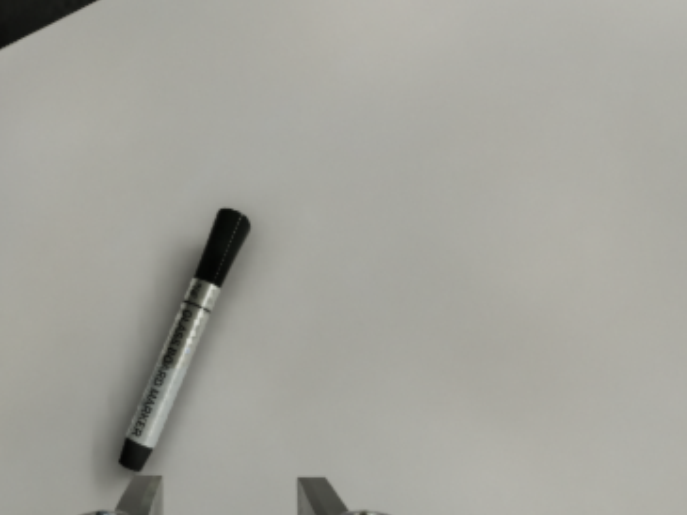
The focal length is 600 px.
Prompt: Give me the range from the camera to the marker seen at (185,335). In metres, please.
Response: About 0.291 m.

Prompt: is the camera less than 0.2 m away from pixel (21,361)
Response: no

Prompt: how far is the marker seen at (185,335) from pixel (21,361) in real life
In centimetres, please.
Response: Estimated: 10.4 cm.

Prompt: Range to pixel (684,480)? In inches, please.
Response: That's 10.9 in.

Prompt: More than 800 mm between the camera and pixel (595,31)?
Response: no

